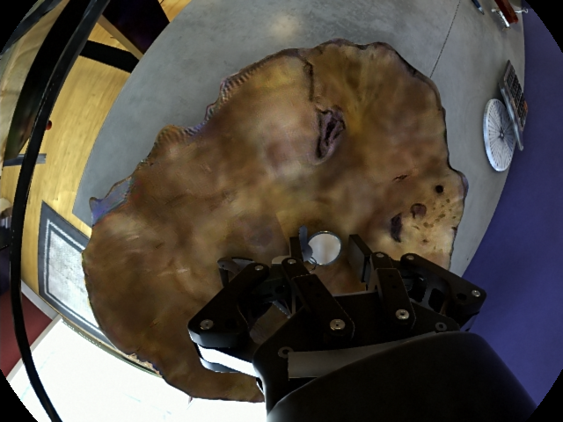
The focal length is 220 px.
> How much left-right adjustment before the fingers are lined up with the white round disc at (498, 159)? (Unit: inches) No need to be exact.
right by 10
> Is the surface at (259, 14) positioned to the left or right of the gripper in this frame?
left
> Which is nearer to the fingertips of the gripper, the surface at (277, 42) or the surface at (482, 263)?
surface at (277, 42)
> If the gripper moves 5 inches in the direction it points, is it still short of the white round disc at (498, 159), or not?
Nope
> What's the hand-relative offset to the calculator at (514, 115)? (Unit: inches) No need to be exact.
right by 11, then up by 6, then forward by 1
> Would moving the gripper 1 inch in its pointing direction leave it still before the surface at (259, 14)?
Nope
